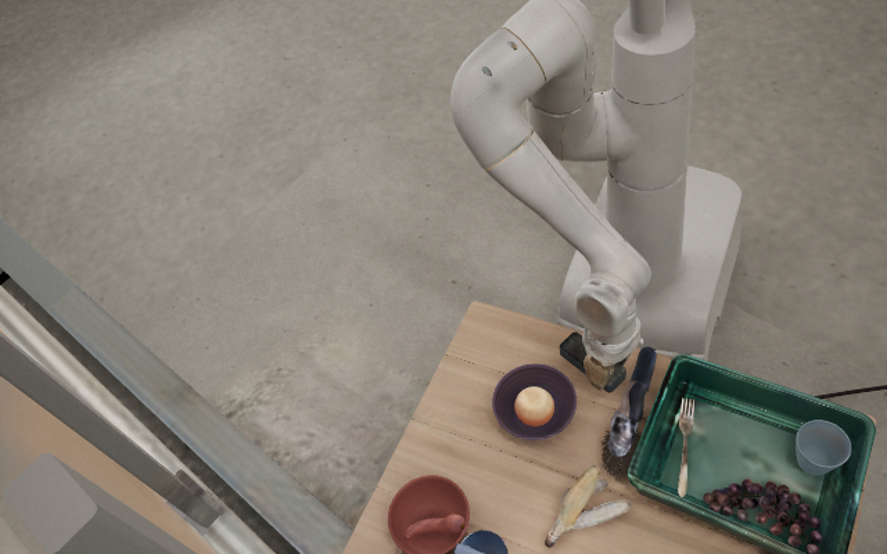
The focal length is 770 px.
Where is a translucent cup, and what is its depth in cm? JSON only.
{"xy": [812, 456], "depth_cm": 133.2}
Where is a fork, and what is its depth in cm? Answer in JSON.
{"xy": [683, 425], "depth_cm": 140.2}
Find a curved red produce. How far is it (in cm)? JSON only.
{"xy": [427, 525], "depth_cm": 135.5}
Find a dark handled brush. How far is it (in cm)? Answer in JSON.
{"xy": [627, 443], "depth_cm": 136.3}
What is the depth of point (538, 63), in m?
1.044
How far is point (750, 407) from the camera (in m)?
1.406
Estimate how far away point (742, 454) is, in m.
1.358
